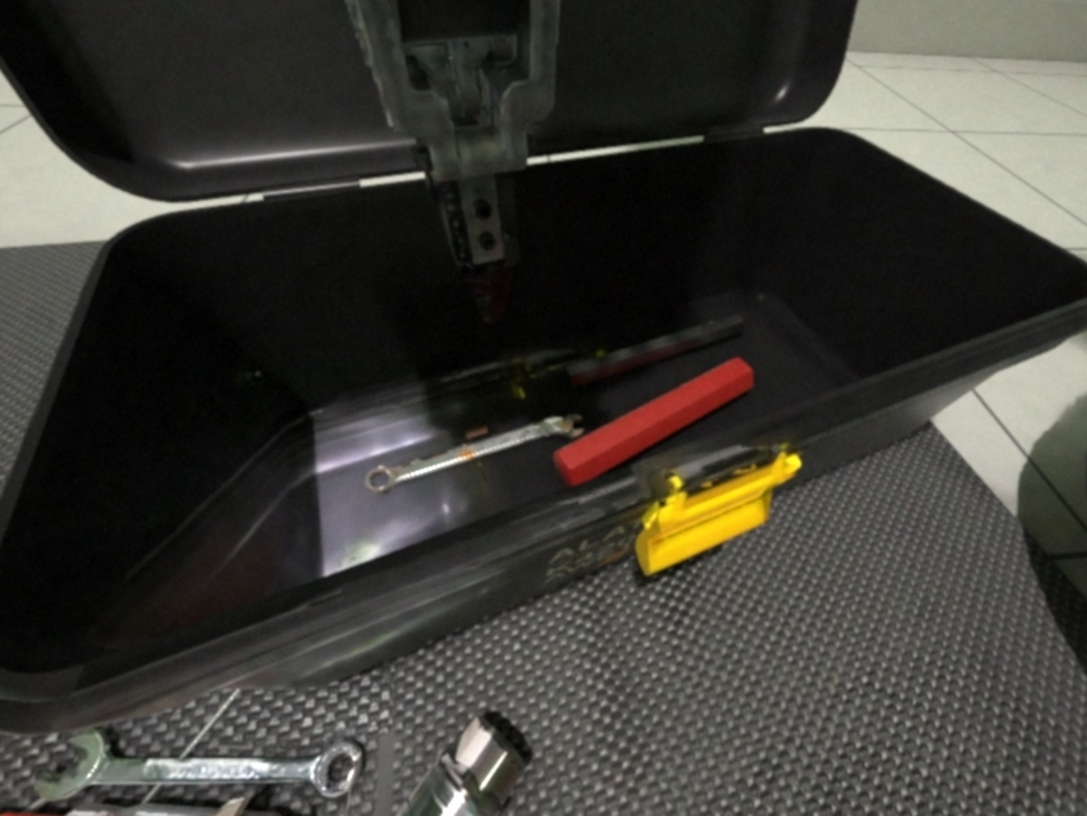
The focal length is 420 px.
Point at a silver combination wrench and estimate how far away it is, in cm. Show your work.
Location: (93, 760)
Opposite edges: (71, 765), (361, 760)
Size in pixels = √((361 - 71)² + (765 - 760)²) = 290 px
True size ≈ 10.6 cm
Depth = focal length · true size / size in pixels = 420 · 10.6 / 290 = 15.4 cm
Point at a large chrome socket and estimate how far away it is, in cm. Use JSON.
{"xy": [468, 790], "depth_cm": 14.4}
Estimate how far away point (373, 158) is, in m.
0.22
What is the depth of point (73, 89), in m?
0.17
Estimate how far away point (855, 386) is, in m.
0.14
